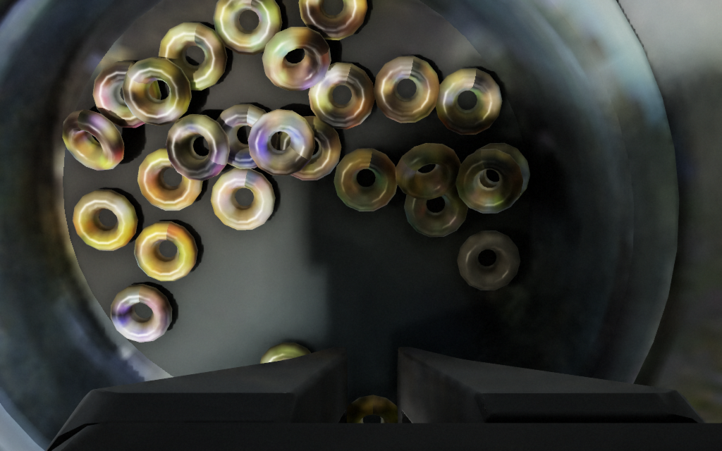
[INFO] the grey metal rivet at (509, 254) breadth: 1 cm
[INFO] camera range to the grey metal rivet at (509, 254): 14 cm
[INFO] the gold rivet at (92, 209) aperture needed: 1 cm
